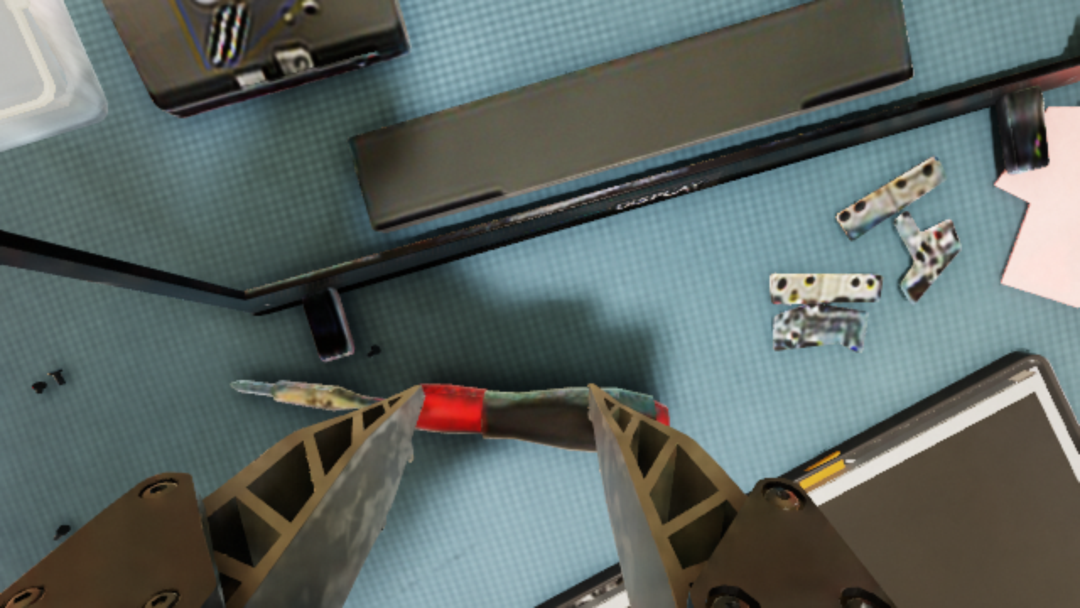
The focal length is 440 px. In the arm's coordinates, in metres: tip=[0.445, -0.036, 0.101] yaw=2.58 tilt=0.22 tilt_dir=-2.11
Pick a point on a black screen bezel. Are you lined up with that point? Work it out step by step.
Black screen bezel: pixel (1016, 110)
Where the gripper would land: (516, 368)
Offset right in the picture ≈ 0.186 m
Offset up in the picture ≈ 0.101 m
Picture right, in the arm's axes = (cos(yaw), sin(yaw)) = (cos(2.58), sin(2.58)) = (-0.846, 0.533)
Picture up, in the arm's axes = (-sin(yaw), cos(yaw)) = (-0.533, -0.846)
Move = offset right · picture right + offset up · picture up = 0.186 · (-0.846, 0.533) + 0.101 · (-0.533, -0.846) = (-0.211, 0.014) m
Target = tip + move = (0.445, -0.036) + (-0.211, 0.014) = (0.234, -0.022) m
Length of the move = √((-0.211)² + 0.014²) = 0.211 m
Lined up (within 0.02 m)? 0.211 ≥ 0.02, so no
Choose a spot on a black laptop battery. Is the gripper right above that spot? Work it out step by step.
Black laptop battery: pixel (616, 130)
Where the gripper would land: (516, 368)
Offset right in the picture ≈ 0.037 m
Offset up in the picture ≈ 0.092 m
Picture right, in the arm's axes = (cos(yaw), sin(yaw)) = (cos(2.58), sin(2.58)) = (-0.846, 0.533)
Picture up, in the arm's axes = (-sin(yaw), cos(yaw)) = (-0.533, -0.846)
Move = offset right · picture right + offset up · picture up = 0.037 · (-0.846, 0.533) + 0.092 · (-0.533, -0.846) = (-0.080, -0.058) m
Target = tip + move = (0.445, -0.036) + (-0.080, -0.058) = (0.365, -0.094) m
Length of the move = √((-0.080)² + (-0.058)²) = 0.099 m
Lined up (within 0.02 m)? 0.099 ≥ 0.02, so no
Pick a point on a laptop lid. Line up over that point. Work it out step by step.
Laptop lid: pixel (937, 399)
Where the gripper would land: (516, 368)
Offset right in the picture ≈ 0.169 m
Offset up in the picture ≈ -0.011 m
Picture right, in the arm's axes = (cos(yaw), sin(yaw)) = (cos(2.58), sin(2.58)) = (-0.846, 0.533)
Picture up, in the arm's axes = (-sin(yaw), cos(yaw)) = (-0.533, -0.846)
Move = offset right · picture right + offset up · picture up = 0.169 · (-0.846, 0.533) + (-0.011) · (-0.533, -0.846) = (-0.137, 0.099) m
Target = tip + move = (0.445, -0.036) + (-0.137, 0.099) = (0.308, 0.063) m
Length of the move = √((-0.137)² + 0.099²) = 0.169 m
Already lined up (within 0.02 m)? 0.169 ≥ 0.02, so no
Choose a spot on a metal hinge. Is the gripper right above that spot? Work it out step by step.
Metal hinge: pixel (891, 201)
Where the gripper would land: (516, 368)
Offset right in the picture ≈ 0.146 m
Offset up in the picture ≈ 0.068 m
Picture right, in the arm's axes = (cos(yaw), sin(yaw)) = (cos(2.58), sin(2.58)) = (-0.846, 0.533)
Picture up, in the arm's axes = (-sin(yaw), cos(yaw)) = (-0.533, -0.846)
Move = offset right · picture right + offset up · picture up = 0.146 · (-0.846, 0.533) + 0.068 · (-0.533, -0.846) = (-0.160, 0.020) m
Target = tip + move = (0.445, -0.036) + (-0.160, 0.020) = (0.285, -0.016) m
Length of the move = √((-0.160)² + 0.020²) = 0.161 m
Lined up (within 0.02 m)? 0.161 ≥ 0.02, so no
